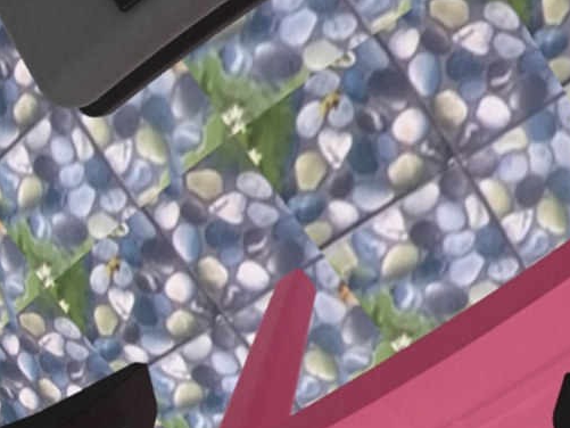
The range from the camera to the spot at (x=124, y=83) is 24.2 inches.
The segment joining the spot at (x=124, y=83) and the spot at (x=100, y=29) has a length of 4.2 inches.
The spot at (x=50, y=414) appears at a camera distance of 3.2 inches.
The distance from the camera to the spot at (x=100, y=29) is 20.2 inches.
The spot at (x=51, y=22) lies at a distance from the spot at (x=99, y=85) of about 3.4 inches.
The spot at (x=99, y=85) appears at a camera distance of 21.8 inches.
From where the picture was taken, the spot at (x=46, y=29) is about 20.4 inches away.
